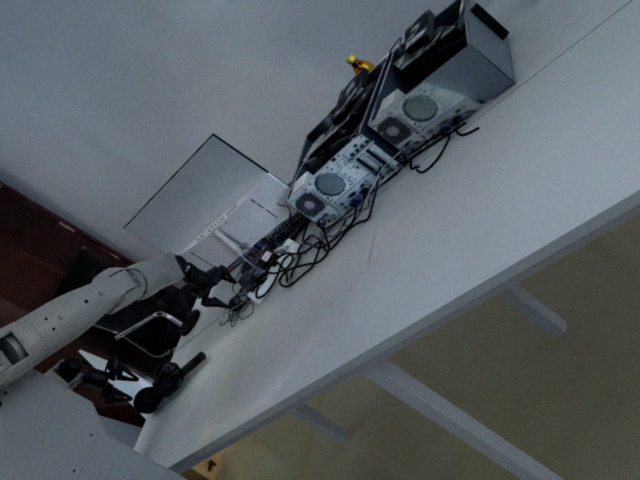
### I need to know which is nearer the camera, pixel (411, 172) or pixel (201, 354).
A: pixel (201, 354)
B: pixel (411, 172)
B

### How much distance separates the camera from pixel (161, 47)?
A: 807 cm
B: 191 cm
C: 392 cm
C

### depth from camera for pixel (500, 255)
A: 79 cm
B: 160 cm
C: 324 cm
B

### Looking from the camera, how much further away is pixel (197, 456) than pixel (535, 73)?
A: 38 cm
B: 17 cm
A

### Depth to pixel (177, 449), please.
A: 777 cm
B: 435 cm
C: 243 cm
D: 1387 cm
C

